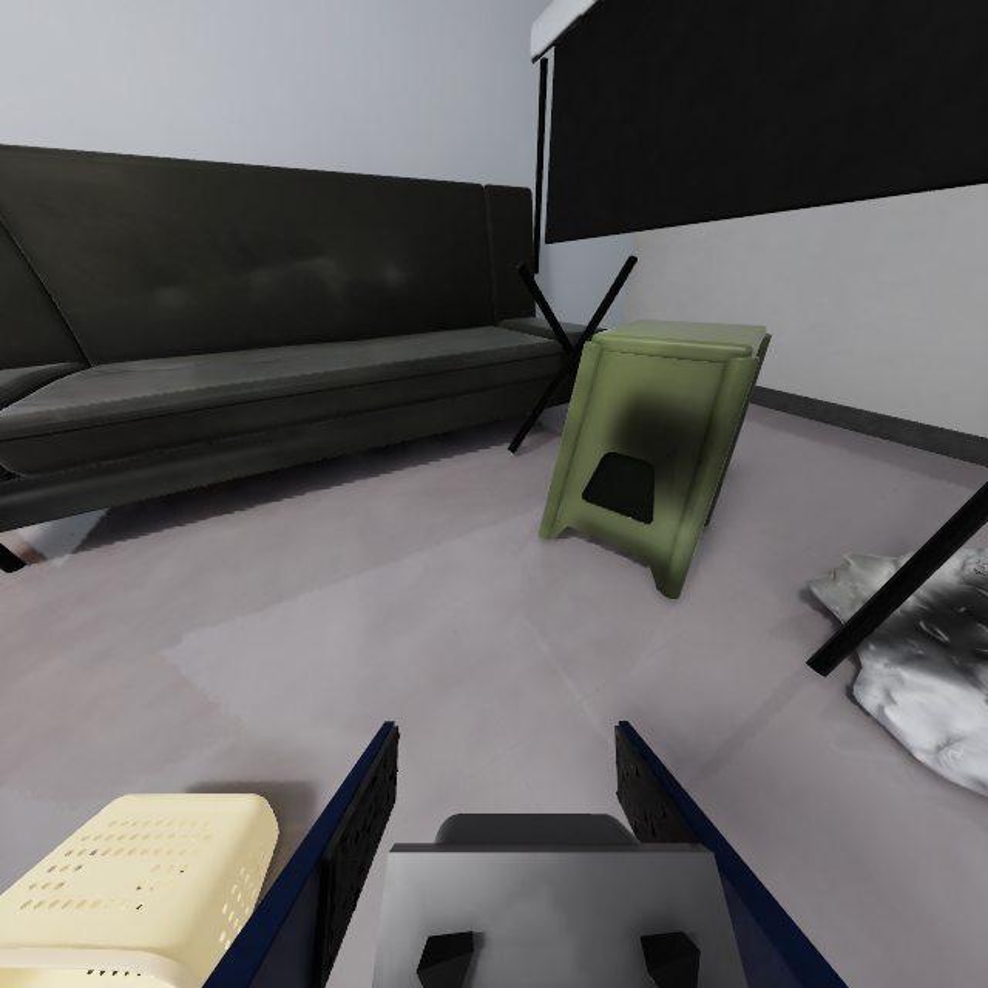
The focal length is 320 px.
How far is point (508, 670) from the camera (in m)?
0.53
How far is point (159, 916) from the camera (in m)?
0.26
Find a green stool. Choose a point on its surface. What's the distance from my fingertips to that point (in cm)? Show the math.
Where the fingertips would meet: at (506, 760), depth ≈ 11.8 cm
Green stool: at (624, 487), depth ≈ 61.7 cm
Ahead = object depth − fingertip depth = 61.7 − 11.8 = 49.9 cm
Right of the fingertips ≈ 24.9 cm
Down from the fingertips ≈ -11.3 cm
Distance = √(ahead² + right² + down²) = √(49.9² + 24.9² + (-11.3)²) = 56.9 cm
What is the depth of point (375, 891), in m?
0.34
